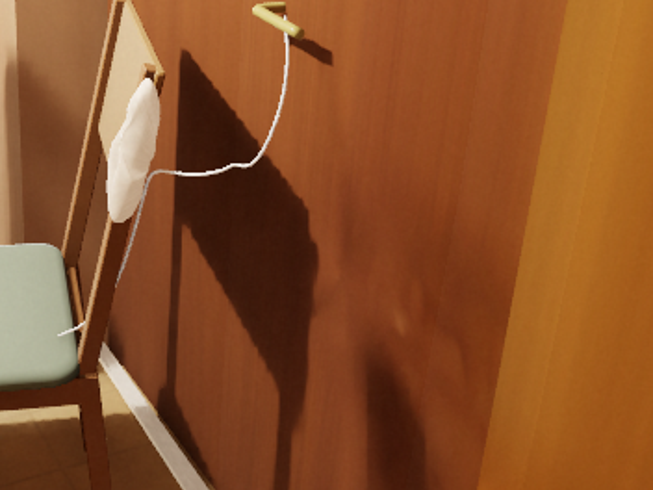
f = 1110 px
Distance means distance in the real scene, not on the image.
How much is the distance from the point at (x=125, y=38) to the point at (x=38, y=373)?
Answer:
0.55 m
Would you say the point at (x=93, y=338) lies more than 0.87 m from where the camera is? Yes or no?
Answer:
Yes
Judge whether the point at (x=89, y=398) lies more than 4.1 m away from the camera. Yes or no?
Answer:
No
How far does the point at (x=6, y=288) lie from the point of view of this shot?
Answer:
1.87 m
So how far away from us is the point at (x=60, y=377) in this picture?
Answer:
1.68 m
